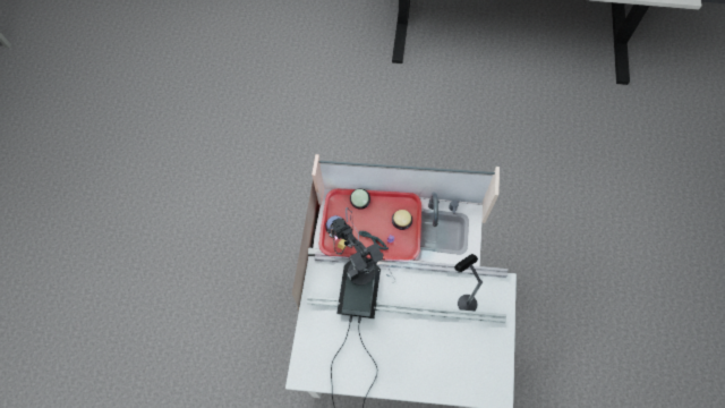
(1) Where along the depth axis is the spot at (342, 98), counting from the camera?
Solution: Roughly 3.54 meters
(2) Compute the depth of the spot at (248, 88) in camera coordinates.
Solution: Roughly 3.58 meters
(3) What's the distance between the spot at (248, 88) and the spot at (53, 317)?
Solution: Roughly 1.70 meters
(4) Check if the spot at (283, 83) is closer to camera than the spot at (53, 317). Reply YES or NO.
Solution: NO
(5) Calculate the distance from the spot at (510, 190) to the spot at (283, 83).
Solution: Roughly 1.54 meters
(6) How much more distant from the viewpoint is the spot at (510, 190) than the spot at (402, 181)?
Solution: Roughly 0.92 meters
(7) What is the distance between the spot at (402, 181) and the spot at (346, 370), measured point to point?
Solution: Roughly 0.77 meters
